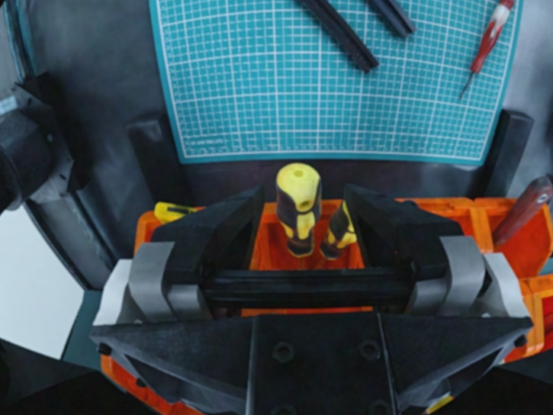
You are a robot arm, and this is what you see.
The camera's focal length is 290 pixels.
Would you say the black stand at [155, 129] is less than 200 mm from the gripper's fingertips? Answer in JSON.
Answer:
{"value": false}
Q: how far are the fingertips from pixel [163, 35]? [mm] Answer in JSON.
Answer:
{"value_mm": 271}
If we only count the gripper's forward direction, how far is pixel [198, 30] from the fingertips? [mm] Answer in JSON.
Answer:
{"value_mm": 197}
